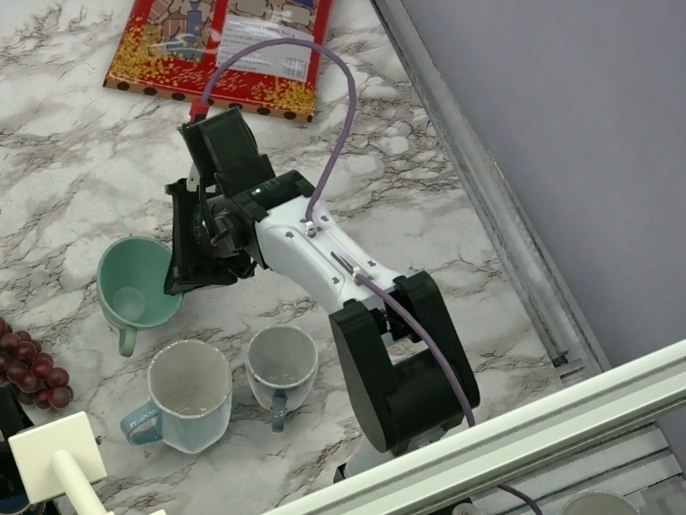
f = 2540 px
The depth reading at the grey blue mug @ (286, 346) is 249 centimetres.
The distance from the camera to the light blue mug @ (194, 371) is 247 centimetres.
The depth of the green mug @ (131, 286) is 250 centimetres.
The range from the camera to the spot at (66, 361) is 253 centimetres.
